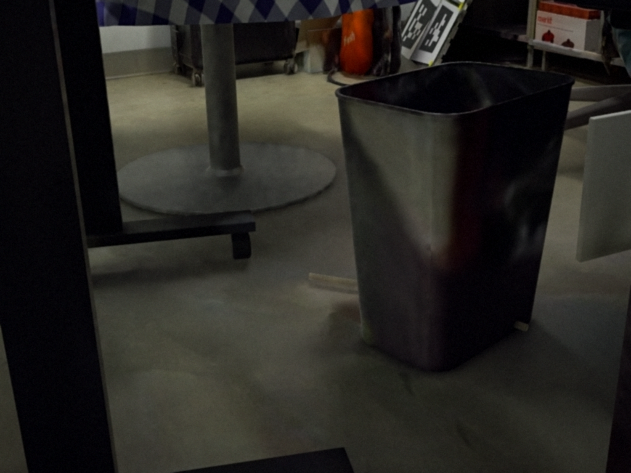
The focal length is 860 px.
In the comparison between point <111, 77> and the waste bin located at <453, 199>, the closer to the camera is the waste bin located at <453, 199>.
The range from the camera to point <267, 34> is 319 cm.
Measured from the camera, the farther of point <442, 183> and point <393, 354> is point <393, 354>.
Point <490, 232> has a depth from the camera of 125 cm.
Between point <89, 405> and point <305, 361>, the one lying at greater depth is point <305, 361>.
The waste bin located at <453, 199> and point <393, 354> sit about 30 cm from each other.
